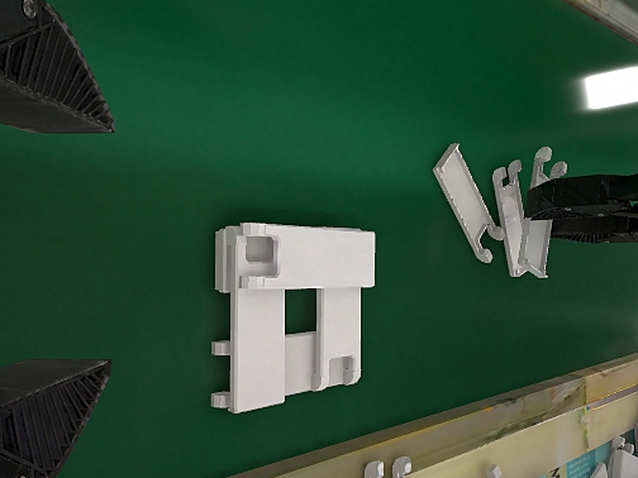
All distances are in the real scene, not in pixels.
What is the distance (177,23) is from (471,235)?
0.32 meters

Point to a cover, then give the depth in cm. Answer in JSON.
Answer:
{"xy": [529, 261], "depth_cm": 52.1}

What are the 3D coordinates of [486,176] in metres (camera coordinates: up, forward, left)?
(0.059, 0.589, -0.157)

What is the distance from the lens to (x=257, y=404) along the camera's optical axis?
369 mm

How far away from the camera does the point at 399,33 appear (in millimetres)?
500

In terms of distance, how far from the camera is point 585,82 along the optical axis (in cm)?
74.4

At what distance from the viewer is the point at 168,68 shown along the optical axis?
0.35 meters

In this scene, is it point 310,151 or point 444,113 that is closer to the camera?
point 310,151

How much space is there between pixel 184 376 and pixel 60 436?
204mm

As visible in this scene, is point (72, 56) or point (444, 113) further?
point (444, 113)

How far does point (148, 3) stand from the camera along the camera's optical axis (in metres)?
0.35

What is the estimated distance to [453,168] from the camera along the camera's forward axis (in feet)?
1.79

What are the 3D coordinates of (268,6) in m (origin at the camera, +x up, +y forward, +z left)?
(0.152, 0.406, 0.033)

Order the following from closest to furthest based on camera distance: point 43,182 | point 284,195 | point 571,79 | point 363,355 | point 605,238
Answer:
point 43,182
point 284,195
point 363,355
point 605,238
point 571,79

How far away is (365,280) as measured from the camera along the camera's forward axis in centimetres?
42.0

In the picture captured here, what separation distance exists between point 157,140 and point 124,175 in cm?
2.8

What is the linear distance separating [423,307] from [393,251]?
6.1cm

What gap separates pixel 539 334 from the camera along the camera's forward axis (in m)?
0.66
